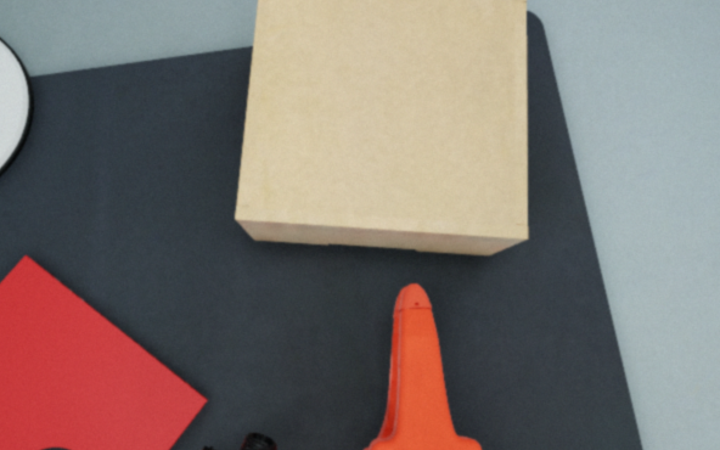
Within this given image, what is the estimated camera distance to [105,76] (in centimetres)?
34.8

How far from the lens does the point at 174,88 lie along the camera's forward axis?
1.145 feet

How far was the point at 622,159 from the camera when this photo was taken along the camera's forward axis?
358 millimetres

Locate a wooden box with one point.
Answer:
(425, 150)

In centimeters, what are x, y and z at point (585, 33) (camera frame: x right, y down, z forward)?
(13.1, -11.2, 37.4)

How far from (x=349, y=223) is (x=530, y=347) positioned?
12.7 centimetres

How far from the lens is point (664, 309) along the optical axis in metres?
0.34

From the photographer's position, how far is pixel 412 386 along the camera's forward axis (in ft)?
0.79

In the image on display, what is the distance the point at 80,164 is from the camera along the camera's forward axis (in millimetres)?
336

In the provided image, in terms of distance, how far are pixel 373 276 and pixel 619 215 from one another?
13.9 centimetres

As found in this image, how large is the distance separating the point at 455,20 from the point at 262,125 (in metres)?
0.10

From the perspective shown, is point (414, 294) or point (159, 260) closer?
point (414, 294)

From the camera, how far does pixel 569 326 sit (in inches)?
13.07

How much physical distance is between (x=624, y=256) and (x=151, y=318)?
0.819 ft

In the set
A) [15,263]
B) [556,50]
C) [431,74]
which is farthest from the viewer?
[556,50]

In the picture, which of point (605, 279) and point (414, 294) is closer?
point (414, 294)

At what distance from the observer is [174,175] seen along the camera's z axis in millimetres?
338

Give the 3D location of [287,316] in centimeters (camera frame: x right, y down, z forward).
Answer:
(-3.7, 4.7, 32.5)
